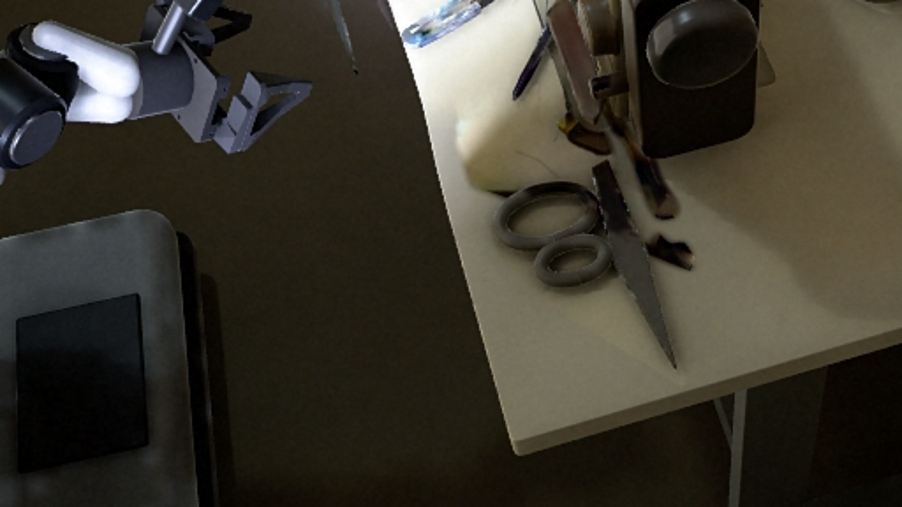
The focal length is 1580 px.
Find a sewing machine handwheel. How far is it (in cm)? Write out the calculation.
Location: (698, 57)
Edge pixels: (651, 67), (751, 17)
Apparent span = √((751 − 651)² + (67 − 17)²) = 112 px
True span ≈ 7.9 cm
Distance = focal length × true span ÷ apparent span = 1580 × 7.9 ÷ 112 = 111.4 cm
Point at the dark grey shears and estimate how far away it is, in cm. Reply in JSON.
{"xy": [633, 277], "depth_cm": 121.8}
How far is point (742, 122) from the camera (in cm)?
126.8
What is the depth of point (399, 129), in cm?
226.7
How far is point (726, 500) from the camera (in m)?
1.93
